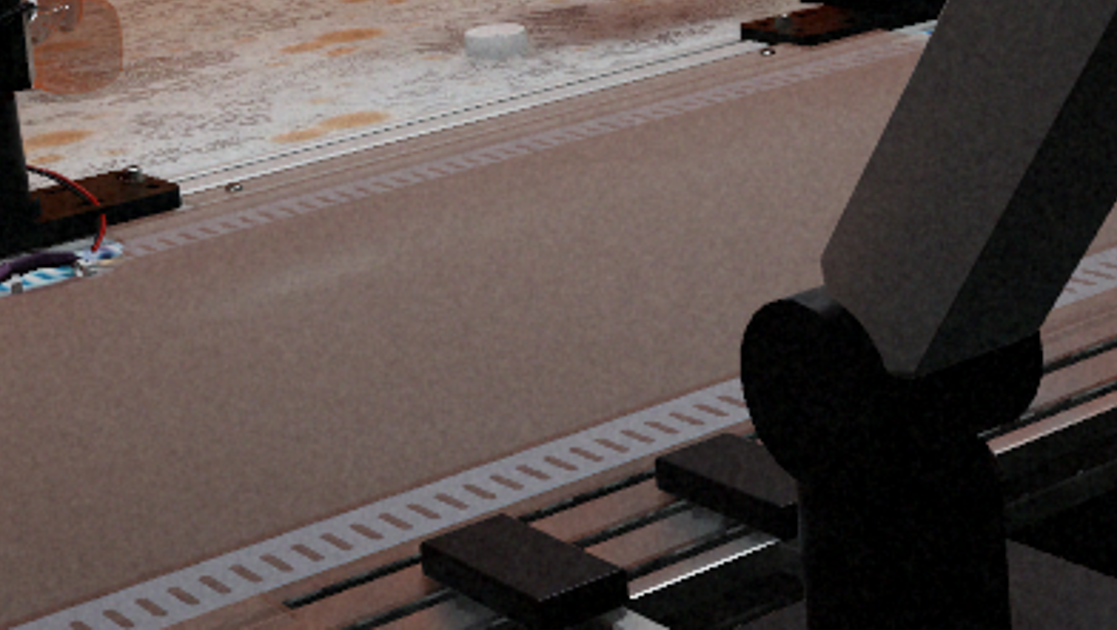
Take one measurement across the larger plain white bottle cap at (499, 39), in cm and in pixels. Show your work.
True size ≈ 3.9 cm
Opposite edges: (464, 45), (526, 36)
Size in pixels = √((526 − 464)² + (45 − 36)²) = 63 px
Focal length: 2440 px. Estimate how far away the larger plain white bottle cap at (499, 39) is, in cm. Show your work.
Depth = focal length × true size ÷ size in pixels = 2440 × 3.9 ÷ 63 = 151.0 cm
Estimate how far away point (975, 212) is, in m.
0.560
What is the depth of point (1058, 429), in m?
0.808
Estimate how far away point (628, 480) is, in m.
0.807
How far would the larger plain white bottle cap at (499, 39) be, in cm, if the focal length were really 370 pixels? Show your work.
Depth = focal length × true size ÷ size in pixels = 370 × 3.9 ÷ 63 = 22.9 cm
